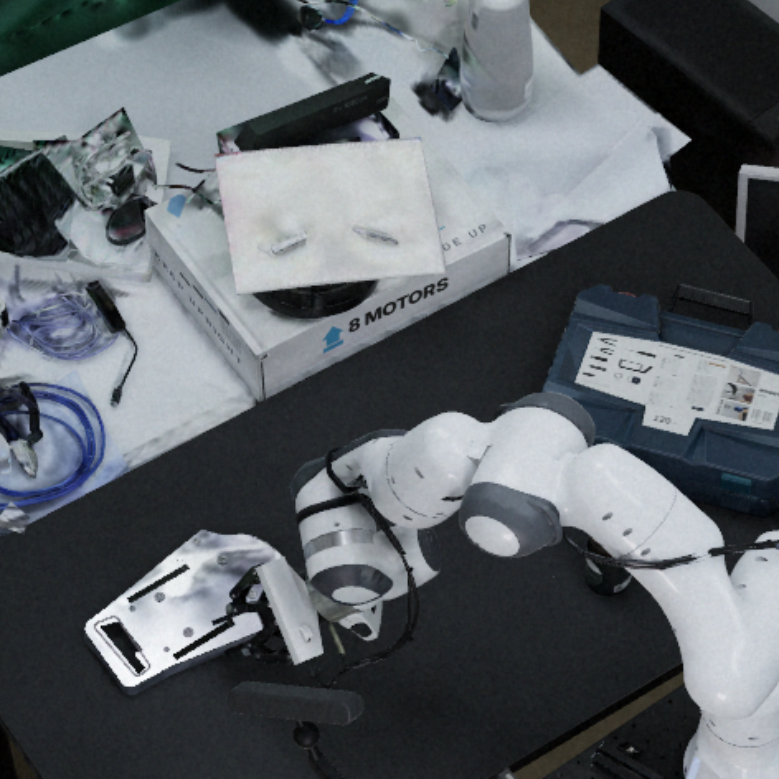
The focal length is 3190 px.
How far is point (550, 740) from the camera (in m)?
4.225
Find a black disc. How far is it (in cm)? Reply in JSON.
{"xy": [322, 299], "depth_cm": 450.3}
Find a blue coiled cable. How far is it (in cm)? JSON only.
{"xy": [50, 497], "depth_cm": 442.1}
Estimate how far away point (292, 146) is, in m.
4.630
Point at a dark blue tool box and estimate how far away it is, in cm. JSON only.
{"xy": [647, 372], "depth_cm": 450.6}
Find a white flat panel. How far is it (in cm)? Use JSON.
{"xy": [269, 207], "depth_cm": 451.7}
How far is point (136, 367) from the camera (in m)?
4.597
